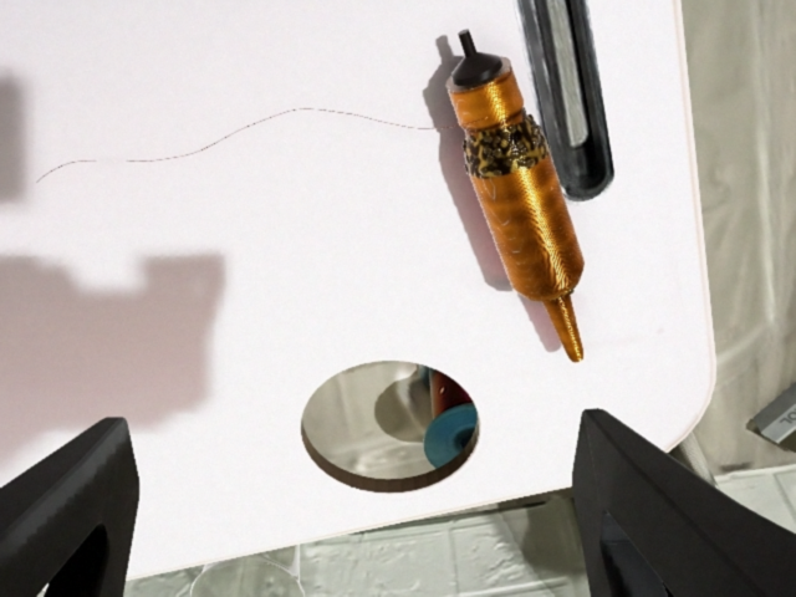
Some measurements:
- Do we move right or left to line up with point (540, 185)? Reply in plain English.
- Going by the photo, right.
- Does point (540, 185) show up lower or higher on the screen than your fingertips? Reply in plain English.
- In the picture, point (540, 185) appears higher than the fingertips.
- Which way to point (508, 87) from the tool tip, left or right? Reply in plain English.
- That's right.
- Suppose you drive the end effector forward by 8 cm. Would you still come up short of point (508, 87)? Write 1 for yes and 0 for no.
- 1
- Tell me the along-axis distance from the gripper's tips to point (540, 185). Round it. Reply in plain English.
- Point (540, 185) is 17 cm ahead.
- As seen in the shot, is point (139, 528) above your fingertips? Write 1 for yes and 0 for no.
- 0.
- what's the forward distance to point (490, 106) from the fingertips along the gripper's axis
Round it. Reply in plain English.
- Around 17 cm to go.
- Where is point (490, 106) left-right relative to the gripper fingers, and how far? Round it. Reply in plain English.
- Roughly 4 cm right.
